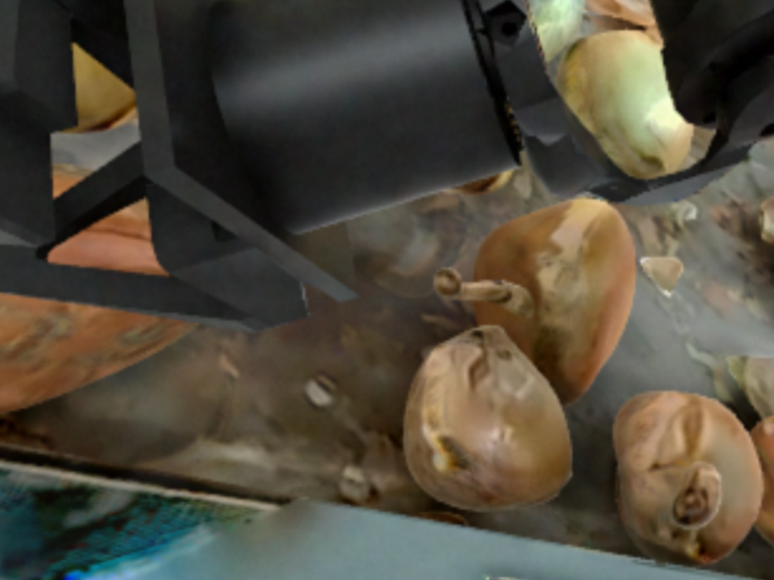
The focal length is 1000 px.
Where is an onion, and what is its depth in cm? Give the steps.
Position in the image: (497, 407)
Opposite edges: (459, 335), (503, 509)
Apparent size = √((503 − 459)² + (509 − 335)²) = 179 px
True size ≈ 7.1 cm
Distance = focal length × true size ÷ apparent size = 1000 × 7.1 ÷ 179 = 39.7 cm
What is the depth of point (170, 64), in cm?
18.5
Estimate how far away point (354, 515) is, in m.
0.350
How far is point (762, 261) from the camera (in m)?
0.617
